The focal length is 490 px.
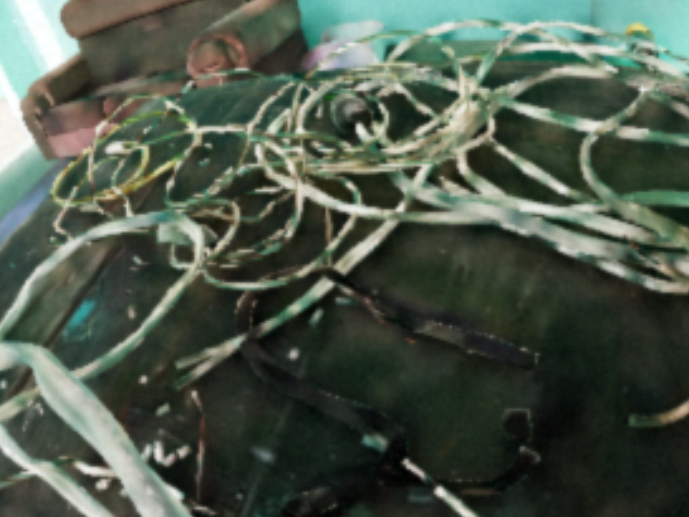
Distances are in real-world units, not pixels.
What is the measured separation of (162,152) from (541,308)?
364mm

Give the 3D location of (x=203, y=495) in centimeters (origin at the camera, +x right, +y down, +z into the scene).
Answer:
(-5.7, 9.6, 17.8)

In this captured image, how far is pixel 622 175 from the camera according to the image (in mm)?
282

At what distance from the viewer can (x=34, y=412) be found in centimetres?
22.9

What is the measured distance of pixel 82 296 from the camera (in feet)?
0.98

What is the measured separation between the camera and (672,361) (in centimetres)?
18.1

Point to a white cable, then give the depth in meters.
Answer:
[576, 215], 0.208 meters

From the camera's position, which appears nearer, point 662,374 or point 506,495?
point 506,495

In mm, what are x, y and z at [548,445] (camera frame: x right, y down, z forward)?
(80, 69, 168)

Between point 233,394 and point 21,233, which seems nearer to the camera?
point 233,394

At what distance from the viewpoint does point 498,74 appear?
42.3 cm

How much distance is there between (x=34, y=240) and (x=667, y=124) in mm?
536

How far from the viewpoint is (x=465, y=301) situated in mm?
230

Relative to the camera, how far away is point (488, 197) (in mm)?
249

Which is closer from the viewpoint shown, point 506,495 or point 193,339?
point 506,495

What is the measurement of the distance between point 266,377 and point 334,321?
0.04 metres

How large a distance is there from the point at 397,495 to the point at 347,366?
65mm

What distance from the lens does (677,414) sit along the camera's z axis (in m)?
0.16
